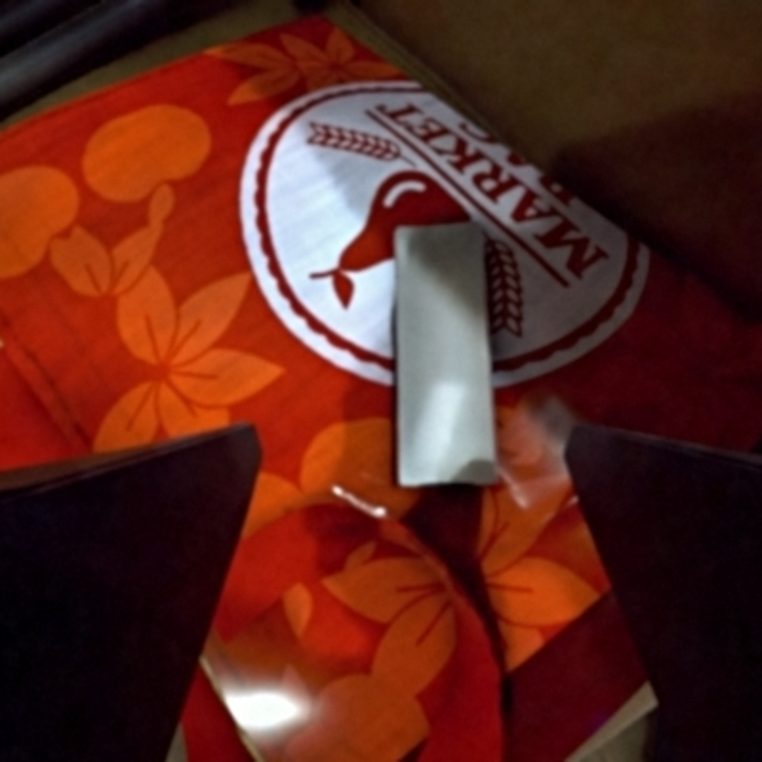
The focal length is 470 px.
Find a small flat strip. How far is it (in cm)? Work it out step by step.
Location: (444, 412)
Opposite edges: (442, 224), (447, 485)
Size in pixels = √((447 − 442)² + (485 − 224)²) = 261 px
Real size ≈ 9.1 cm
Depth = focal length × real size ÷ size in pixels = 470 × 9.1 ÷ 261 = 16.4 cm
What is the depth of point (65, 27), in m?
0.233
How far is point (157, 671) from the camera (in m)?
0.068
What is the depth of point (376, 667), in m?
0.138
